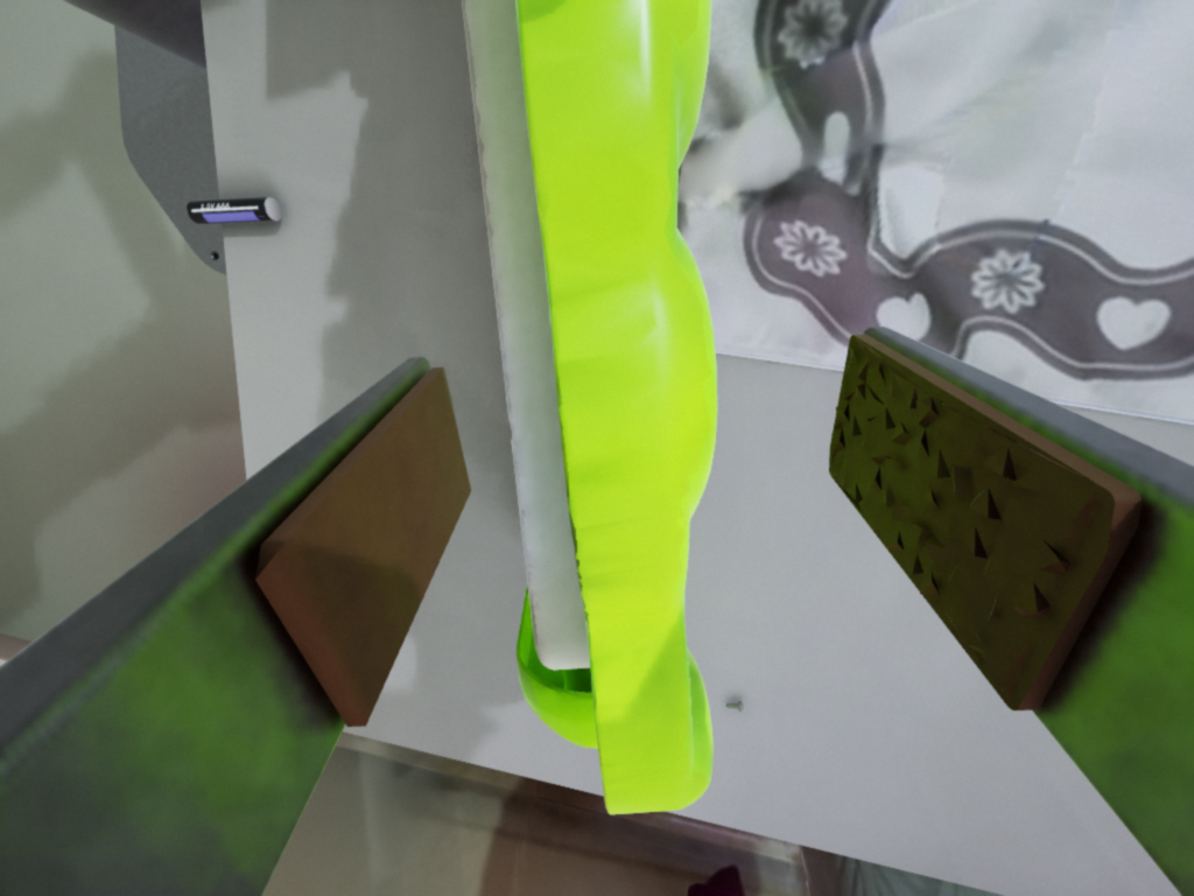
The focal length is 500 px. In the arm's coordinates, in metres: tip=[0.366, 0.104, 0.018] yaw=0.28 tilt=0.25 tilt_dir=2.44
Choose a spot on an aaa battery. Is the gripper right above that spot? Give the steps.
Aaa battery: pixel (210, 214)
Where the gripper would land: (651, 400)
Gap right in the picture ≈ -0.213 m
Gap up in the picture ≈ 0.074 m
Picture right, in the arm's axes = (cos(yaw), sin(yaw)) = (cos(0.28), sin(0.28)) = (0.961, 0.276)
Picture up, in the arm's axes = (-sin(yaw), cos(yaw)) = (-0.276, 0.961)
Move = gap right * picture right + gap up * picture up = -0.213 * (0.961, 0.276) + 0.074 * (-0.276, 0.961) = (-0.225, 0.012) m
Goal = tip + move = (0.366, 0.104) + (-0.225, 0.012) = (0.141, 0.116) m
Distance to move = sqrt((-0.225)^2 + 0.012^2) = 0.225 m
Lined up (within 0.02 m)? 0.225 >= 0.02, so no
